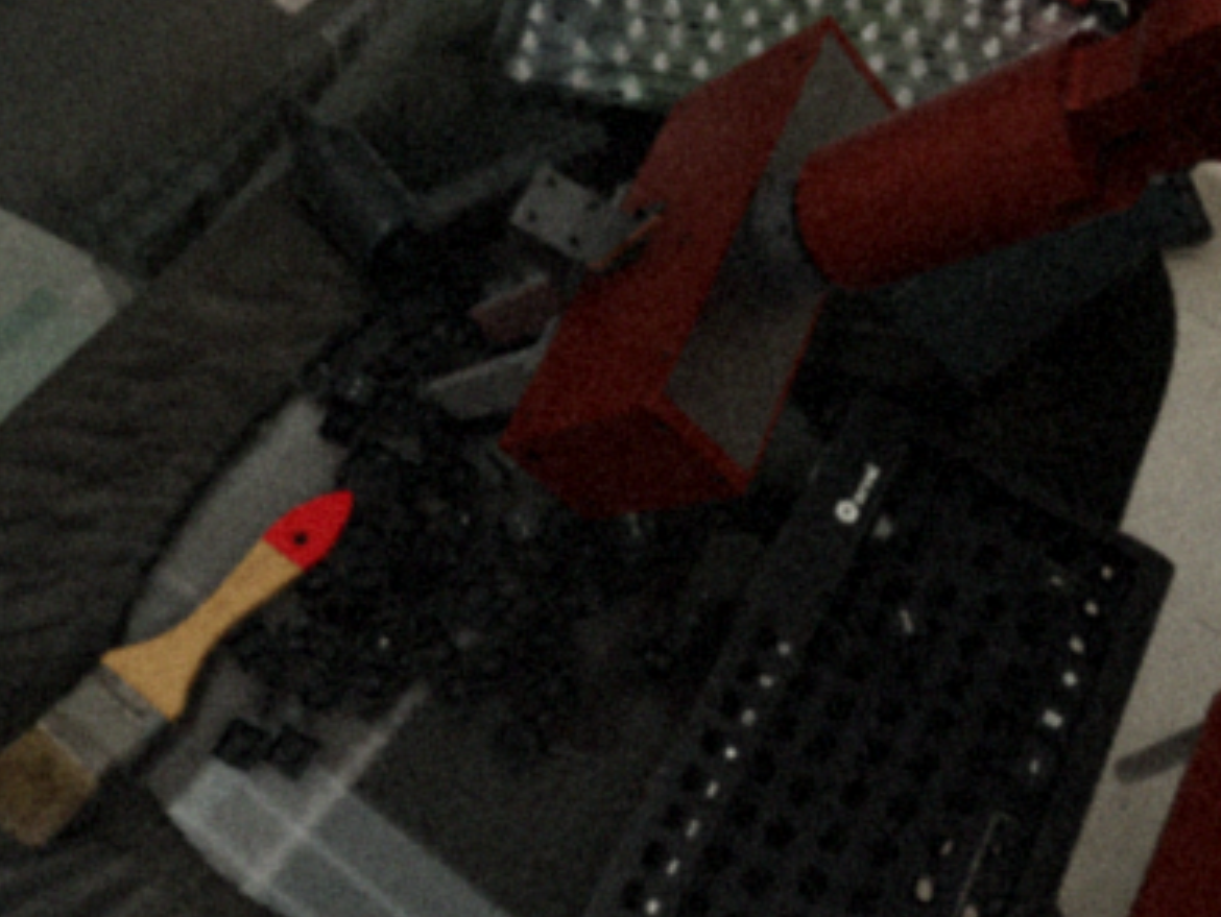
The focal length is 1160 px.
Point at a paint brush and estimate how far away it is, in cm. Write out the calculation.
Position in the image: (17, 787)
Edge pixels: (4, 816), (353, 495)
Apparent size = √((353 - 4)² + (816 - 495)²) = 474 px
Physical size ≈ 17.7 cm
Depth = focal length × physical size / apparent size = 1160 × 17.7 / 474 = 43.3 cm
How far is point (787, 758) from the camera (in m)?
0.454
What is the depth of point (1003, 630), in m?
0.486
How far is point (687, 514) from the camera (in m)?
0.509
